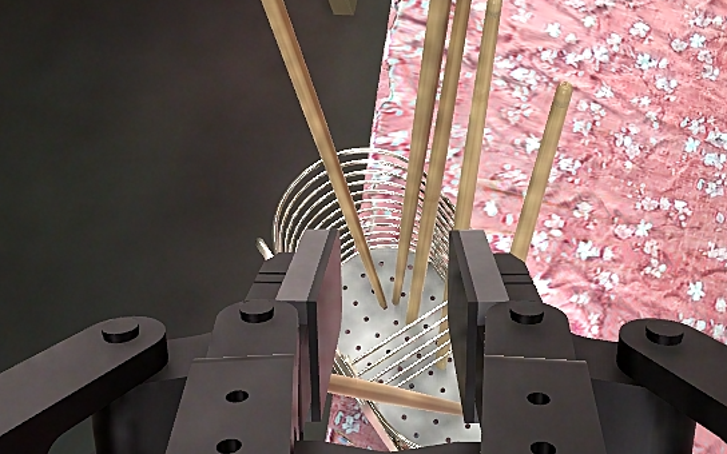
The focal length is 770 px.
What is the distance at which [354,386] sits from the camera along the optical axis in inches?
10.04

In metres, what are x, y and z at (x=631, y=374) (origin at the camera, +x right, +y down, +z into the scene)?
(0.037, 0.020, 0.104)

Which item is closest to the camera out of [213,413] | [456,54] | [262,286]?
[213,413]

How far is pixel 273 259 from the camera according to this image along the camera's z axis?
149mm

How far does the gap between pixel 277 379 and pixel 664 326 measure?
0.055m

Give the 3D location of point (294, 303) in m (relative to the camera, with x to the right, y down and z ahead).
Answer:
(-0.011, 0.012, 0.122)

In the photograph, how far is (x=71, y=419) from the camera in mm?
96

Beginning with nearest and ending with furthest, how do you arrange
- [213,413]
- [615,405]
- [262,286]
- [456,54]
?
[213,413] → [615,405] → [262,286] → [456,54]

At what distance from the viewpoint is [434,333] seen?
1.501 feet

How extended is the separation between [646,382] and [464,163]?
0.645 feet

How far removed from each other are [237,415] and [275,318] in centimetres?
3.3

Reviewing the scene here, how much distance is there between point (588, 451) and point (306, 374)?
0.057 metres

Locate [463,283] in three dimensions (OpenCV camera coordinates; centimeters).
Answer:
(1.7, 0.9, 12.7)

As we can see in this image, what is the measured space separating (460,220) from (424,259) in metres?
0.067

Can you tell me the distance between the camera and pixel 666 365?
9.9 cm

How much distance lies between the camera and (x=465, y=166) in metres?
0.293

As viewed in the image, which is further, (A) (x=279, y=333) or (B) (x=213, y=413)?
(A) (x=279, y=333)

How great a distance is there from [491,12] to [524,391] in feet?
0.562

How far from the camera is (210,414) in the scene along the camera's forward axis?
81 millimetres

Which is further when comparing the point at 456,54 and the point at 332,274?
the point at 456,54

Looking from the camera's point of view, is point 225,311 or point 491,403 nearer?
point 491,403

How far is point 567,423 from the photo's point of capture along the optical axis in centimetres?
7.8

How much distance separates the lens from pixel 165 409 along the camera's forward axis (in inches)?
4.29
